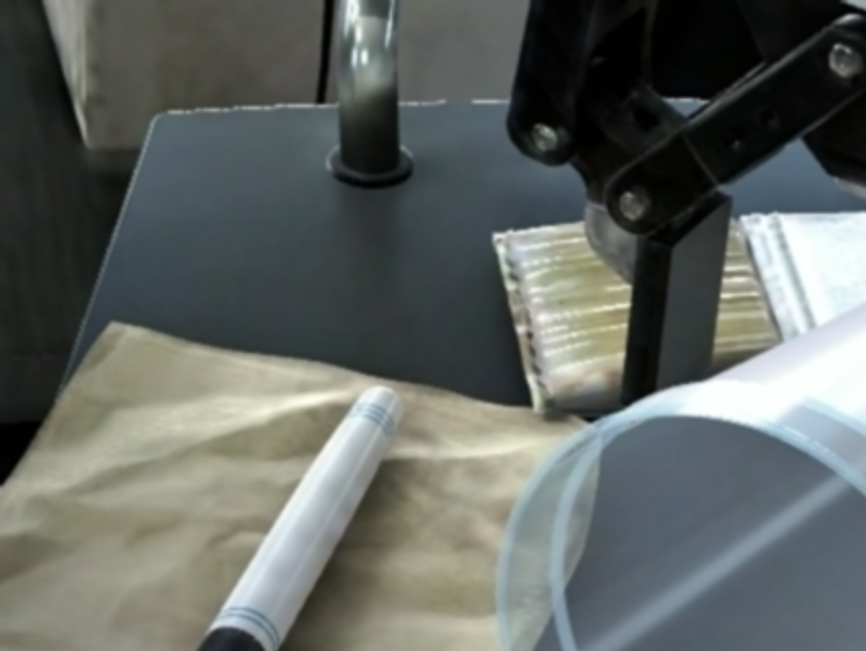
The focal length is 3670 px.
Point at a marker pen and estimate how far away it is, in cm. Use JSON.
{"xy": [333, 506], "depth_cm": 67.2}
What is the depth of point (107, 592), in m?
0.661
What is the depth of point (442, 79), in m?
2.156
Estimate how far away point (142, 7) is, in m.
2.072
